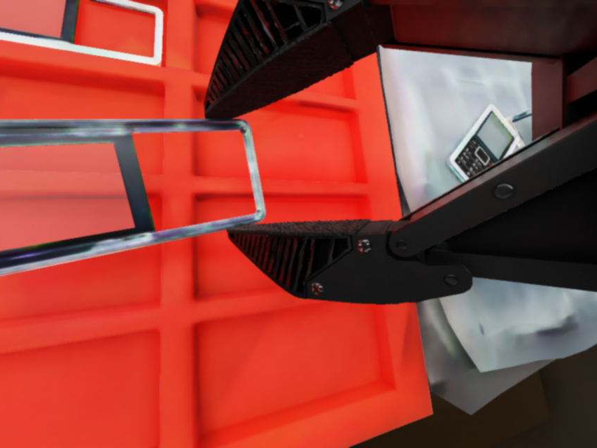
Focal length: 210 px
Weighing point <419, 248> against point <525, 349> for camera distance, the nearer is point <419, 248>.
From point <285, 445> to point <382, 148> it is 242 mm.
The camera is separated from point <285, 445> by 137 mm.
